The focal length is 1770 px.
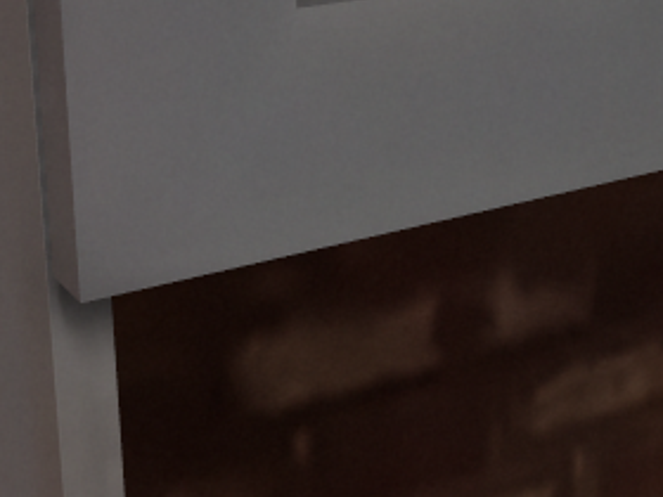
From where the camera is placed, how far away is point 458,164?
43.8cm

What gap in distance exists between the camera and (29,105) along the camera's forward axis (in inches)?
15.20

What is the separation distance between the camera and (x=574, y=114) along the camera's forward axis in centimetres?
45.7

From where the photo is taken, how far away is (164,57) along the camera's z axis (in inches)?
15.10

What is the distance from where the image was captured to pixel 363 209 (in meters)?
0.424

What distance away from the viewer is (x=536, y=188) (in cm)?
45.5

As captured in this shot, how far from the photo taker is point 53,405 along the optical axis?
407 mm

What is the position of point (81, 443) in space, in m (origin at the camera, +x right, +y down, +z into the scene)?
(-0.058, 0.045, 0.411)

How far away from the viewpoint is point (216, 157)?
0.397m

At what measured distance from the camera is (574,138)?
18.05 inches
